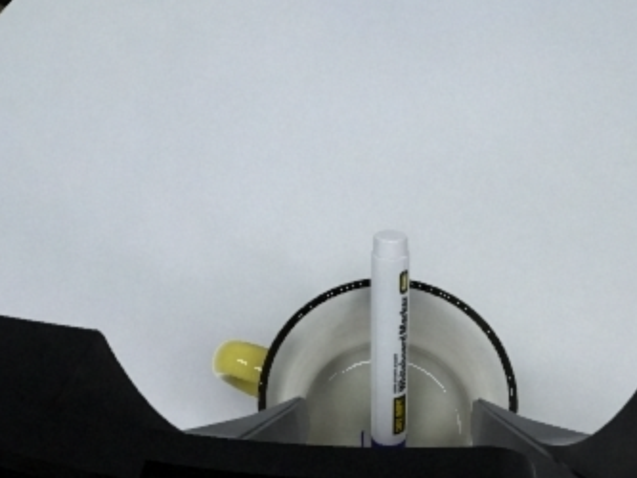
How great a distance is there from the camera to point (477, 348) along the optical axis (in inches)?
8.68

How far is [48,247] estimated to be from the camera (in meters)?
0.35

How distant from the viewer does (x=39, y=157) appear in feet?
1.26

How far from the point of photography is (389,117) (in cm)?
37.1

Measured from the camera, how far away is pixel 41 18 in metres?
0.46

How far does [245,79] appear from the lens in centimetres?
39.8

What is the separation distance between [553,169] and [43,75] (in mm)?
394

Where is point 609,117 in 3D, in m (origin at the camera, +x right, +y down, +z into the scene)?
(0.200, -0.081, 0.355)

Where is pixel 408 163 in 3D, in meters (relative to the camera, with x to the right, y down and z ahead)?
(0.056, -0.047, 0.354)

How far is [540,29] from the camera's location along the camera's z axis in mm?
397

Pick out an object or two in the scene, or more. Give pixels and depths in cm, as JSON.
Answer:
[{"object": "white marker pen", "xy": [385, 381], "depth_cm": 22.5}]

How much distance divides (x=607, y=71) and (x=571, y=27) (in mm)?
51

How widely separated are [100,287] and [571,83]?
344 mm

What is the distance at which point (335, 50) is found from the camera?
0.40m
